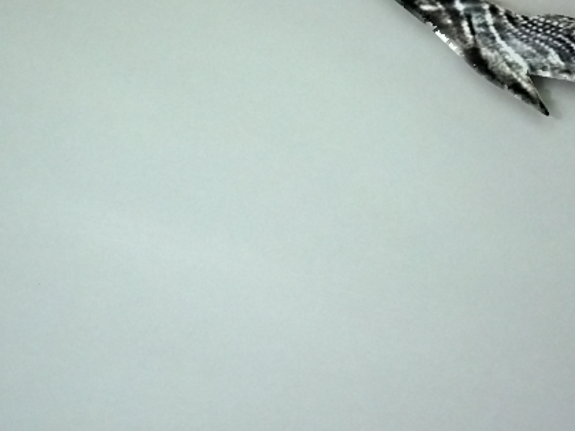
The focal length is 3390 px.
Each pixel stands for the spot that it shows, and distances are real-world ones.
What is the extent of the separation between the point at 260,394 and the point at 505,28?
0.763 ft

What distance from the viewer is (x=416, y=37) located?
5.134 feet

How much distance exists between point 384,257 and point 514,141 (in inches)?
3.53

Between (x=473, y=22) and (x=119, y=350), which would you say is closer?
(x=119, y=350)

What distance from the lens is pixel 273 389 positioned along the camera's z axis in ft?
4.723

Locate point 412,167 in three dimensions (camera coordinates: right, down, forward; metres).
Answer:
(0.056, -0.021, 1.516)

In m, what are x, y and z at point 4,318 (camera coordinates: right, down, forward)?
(-0.122, 0.044, 1.462)

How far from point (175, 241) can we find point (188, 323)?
0.045m

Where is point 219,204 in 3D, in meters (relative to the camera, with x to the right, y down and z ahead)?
(-0.030, -0.005, 1.502)

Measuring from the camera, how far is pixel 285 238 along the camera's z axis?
58.68 inches

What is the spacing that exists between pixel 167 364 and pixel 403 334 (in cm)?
10.2

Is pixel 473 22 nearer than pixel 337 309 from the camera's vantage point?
No

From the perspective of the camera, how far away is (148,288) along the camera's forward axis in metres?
1.473

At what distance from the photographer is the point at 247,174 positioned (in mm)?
1513

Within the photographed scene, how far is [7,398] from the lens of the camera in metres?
1.435

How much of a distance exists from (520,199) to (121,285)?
0.183 meters

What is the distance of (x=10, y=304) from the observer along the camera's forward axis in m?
1.467

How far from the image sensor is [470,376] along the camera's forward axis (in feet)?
4.739

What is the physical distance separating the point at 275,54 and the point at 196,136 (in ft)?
0.200

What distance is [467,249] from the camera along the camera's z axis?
4.880ft

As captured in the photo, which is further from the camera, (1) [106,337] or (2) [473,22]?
(2) [473,22]
